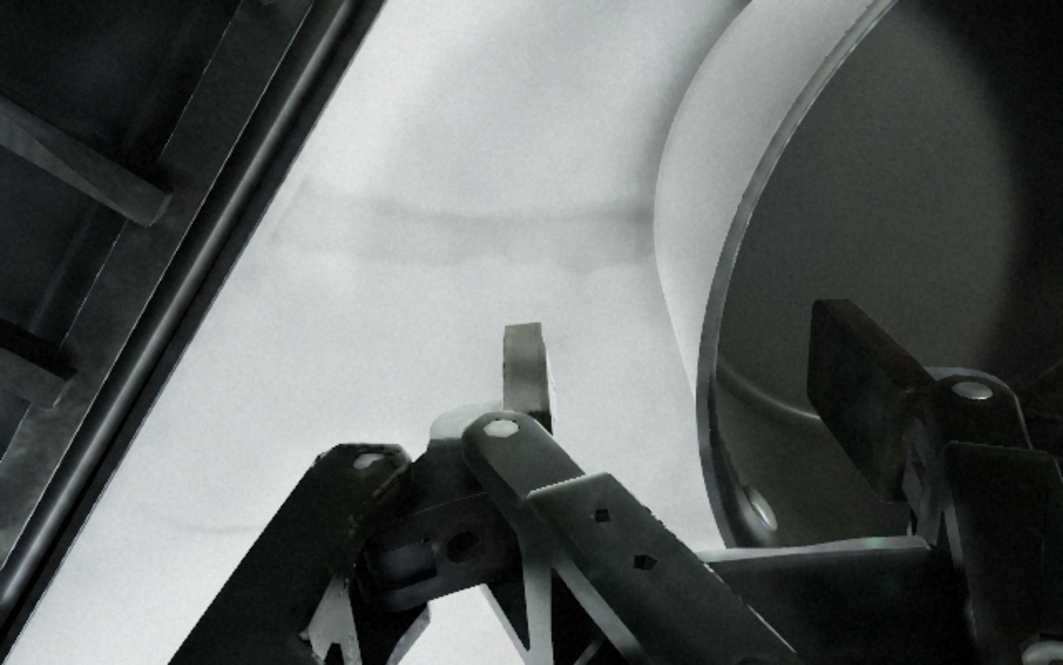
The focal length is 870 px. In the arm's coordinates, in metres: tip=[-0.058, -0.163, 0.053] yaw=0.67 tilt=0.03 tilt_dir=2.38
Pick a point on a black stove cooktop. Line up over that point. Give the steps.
Black stove cooktop: pixel (40, 451)
Where the gripper would land: (617, 239)
Gap right in the image ≈ -0.163 m
Gap up in the image ≈ -0.042 m
Image right, in the arm's axes = (cos(yaw), sin(yaw)) = (cos(0.67), sin(0.67)) = (0.784, 0.621)
Image up, in the arm's axes = (-sin(yaw), cos(yaw)) = (-0.621, 0.784)
Move = gap right × image right + gap up × image up = -0.163 × (0.784, 0.621) + (-0.042) × (-0.621, 0.784) = (-0.102, -0.134) m
Goal = tip + move = (-0.058, -0.163) + (-0.102, -0.134) = (-0.160, -0.297) m
Distance to move = √((-0.102)² + (-0.134)²) = 0.168 m
Lined up already (within 0.02 m)? 0.168 ≥ 0.02, so no
